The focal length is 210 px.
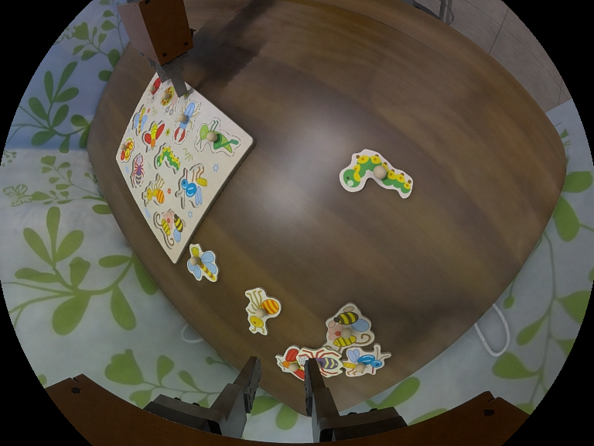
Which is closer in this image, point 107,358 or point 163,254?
point 107,358

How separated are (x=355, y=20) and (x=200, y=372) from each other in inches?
21.30

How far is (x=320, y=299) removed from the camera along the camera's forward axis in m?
0.223

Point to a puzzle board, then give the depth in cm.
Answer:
(189, 173), 25.3 cm

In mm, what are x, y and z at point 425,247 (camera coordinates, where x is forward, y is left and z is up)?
(182, -129, -25)

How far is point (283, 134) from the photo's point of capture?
0.211m

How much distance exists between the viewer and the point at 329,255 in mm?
214

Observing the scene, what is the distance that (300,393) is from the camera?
0.256m

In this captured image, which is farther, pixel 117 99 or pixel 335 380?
pixel 117 99

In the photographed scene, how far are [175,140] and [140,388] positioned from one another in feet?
1.165

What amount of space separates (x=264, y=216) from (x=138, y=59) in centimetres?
52.2

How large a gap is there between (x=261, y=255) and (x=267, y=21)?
323 mm

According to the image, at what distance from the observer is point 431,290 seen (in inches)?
7.23

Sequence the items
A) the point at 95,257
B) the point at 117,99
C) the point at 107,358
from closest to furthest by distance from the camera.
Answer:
the point at 107,358 → the point at 95,257 → the point at 117,99

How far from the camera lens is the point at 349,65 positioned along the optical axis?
0.177 m

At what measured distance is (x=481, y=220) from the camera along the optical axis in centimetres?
15.8

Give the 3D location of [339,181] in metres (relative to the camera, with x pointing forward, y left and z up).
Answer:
(0.200, -0.042, 0.041)

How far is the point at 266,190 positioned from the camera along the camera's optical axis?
0.225m
